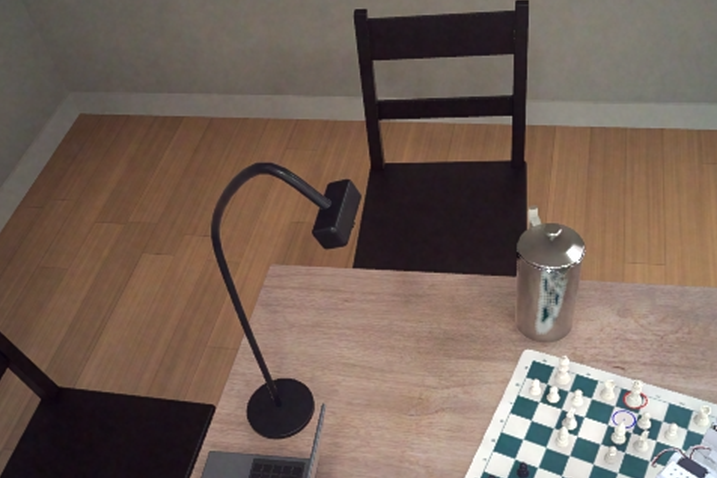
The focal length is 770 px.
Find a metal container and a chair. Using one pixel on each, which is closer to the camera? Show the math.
Metal container: at (547, 287), depth ≈ 123.7 cm
Chair: at (402, 231), depth ≈ 195.9 cm
Depths: 123.7 < 195.9
Closer: metal container
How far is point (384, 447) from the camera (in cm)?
126.9
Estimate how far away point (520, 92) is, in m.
1.90
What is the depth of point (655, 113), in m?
2.71
